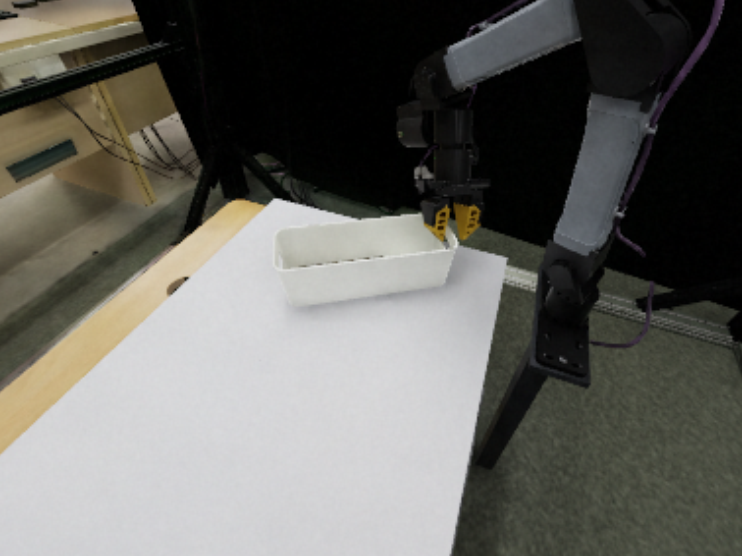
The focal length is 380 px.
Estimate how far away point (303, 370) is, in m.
0.514
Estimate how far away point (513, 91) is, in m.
1.241
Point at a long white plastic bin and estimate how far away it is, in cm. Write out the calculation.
Position in the image: (401, 234)
Opposite edges: (361, 220), (369, 296)
Span in pixels = √((369 - 361)² + (296 - 220)²) = 76 px
Actual span ≈ 12.5 cm
Distance = focal length · actual span / span in pixels = 380 · 12.5 / 76 = 62.5 cm
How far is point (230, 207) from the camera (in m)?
0.809
